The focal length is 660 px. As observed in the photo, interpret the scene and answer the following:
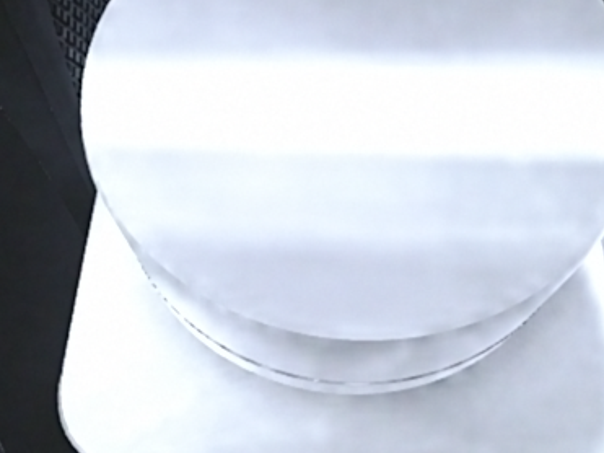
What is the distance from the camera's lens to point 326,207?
4.3 centimetres

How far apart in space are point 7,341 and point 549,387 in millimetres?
243

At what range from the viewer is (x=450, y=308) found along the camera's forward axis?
0.132 feet

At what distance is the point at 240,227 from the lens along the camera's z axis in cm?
4.2

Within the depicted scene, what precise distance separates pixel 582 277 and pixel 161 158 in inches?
1.65

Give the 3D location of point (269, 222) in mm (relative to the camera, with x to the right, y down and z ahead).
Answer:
(-2, 0, 42)

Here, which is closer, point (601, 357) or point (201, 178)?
point (201, 178)

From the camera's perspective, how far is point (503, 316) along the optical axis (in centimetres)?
4.1

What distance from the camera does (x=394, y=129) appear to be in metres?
0.04

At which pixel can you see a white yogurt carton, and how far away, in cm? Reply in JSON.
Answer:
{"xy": [389, 334], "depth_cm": 4.0}

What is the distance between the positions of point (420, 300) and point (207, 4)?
27mm

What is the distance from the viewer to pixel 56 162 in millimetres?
75

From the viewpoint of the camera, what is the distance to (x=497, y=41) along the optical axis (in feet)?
0.16

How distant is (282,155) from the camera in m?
0.04

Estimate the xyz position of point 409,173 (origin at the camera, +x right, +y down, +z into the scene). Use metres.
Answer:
(0.007, -0.004, 0.044)
